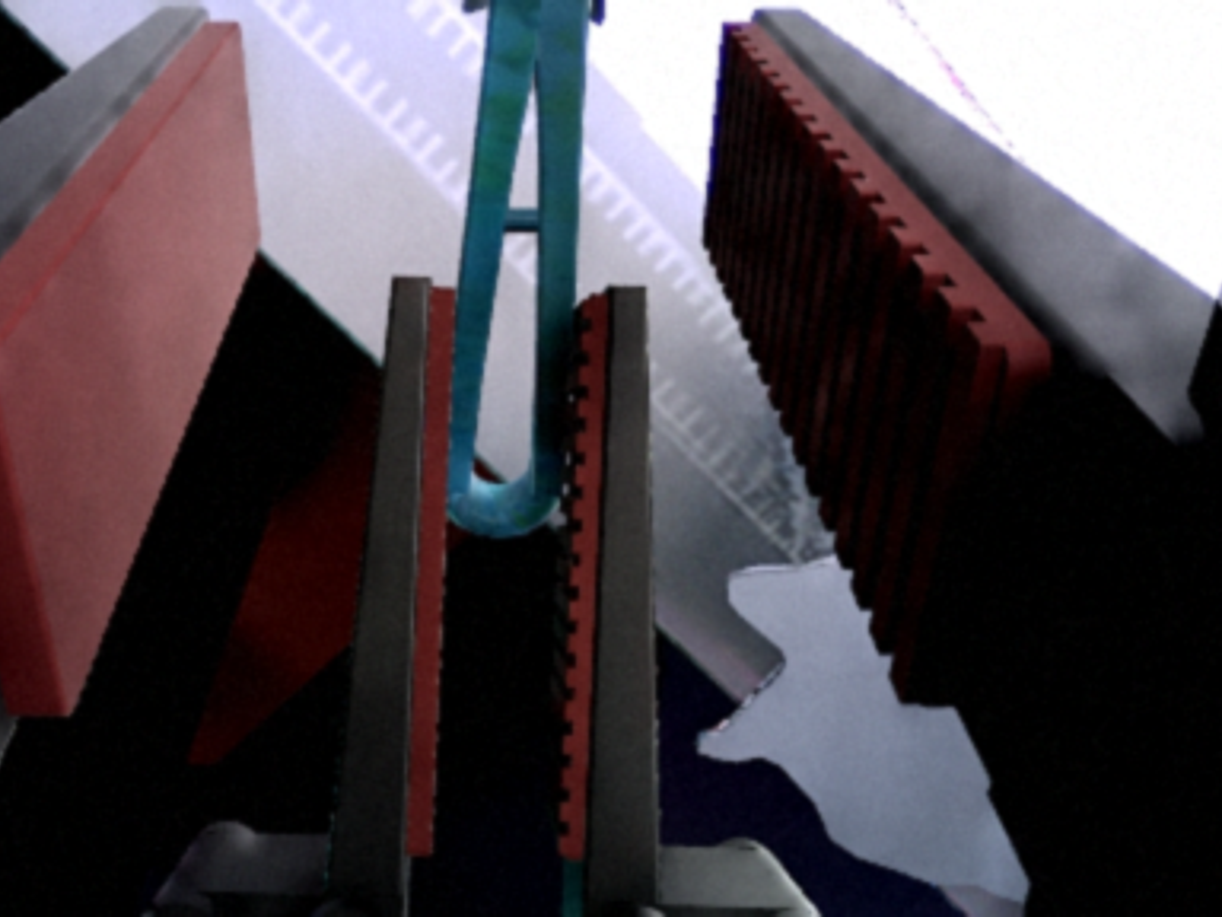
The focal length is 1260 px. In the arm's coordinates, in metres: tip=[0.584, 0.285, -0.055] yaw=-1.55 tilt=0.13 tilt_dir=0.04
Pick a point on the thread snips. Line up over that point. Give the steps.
Thread snips: at (536, 42)
Where the gripper would land: (480, 86)
Error right in the picture ≈ 0.007 m
Error up in the picture ≈ 0.006 m
Picture right, in the arm's axes = (cos(yaw), sin(yaw)) = (cos(-1.55), sin(-1.55)) = (0.021, -1.000)
Picture up, in the arm's axes = (-sin(yaw), cos(yaw)) = (1.000, 0.021)
Move = error right * picture right + error up * picture up = 0.007 * (0.021, -1.000) + 0.006 * (1.000, 0.021) = (0.006, -0.007) m
Target = tip + move = (0.584, 0.285) + (0.006, -0.007) = (0.590, 0.278) m
Distance to move = sqrt(0.006^2 + (-0.007)^2) = 0.009 m
Lined up before the move (within 0.02 m)? 0.009 < 0.02, so yes
